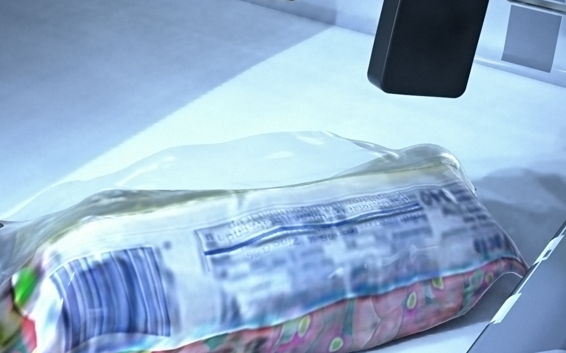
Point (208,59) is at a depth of 46.0 centimeters.
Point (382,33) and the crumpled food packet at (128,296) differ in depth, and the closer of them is point (382,33).
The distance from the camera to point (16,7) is 50.9 centimeters.
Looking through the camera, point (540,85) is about 45.5 centimeters away.
